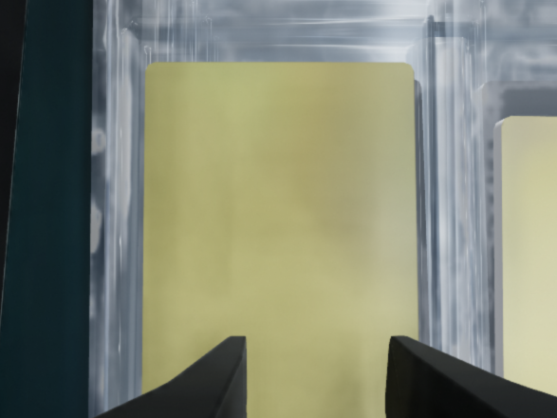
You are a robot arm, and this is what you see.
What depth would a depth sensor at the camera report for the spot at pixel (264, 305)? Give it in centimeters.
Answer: 12.9 centimetres
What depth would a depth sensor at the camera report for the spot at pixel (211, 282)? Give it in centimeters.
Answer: 12.9 centimetres
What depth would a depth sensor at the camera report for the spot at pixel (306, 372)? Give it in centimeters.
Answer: 12.9 centimetres
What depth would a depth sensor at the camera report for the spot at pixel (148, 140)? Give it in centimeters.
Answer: 13.1 centimetres
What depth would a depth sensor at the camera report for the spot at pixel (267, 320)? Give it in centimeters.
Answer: 12.9 centimetres
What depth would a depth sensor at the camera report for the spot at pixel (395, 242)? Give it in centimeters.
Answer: 13.1 centimetres
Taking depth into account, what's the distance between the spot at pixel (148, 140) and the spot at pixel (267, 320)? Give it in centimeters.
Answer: 4.2 centimetres
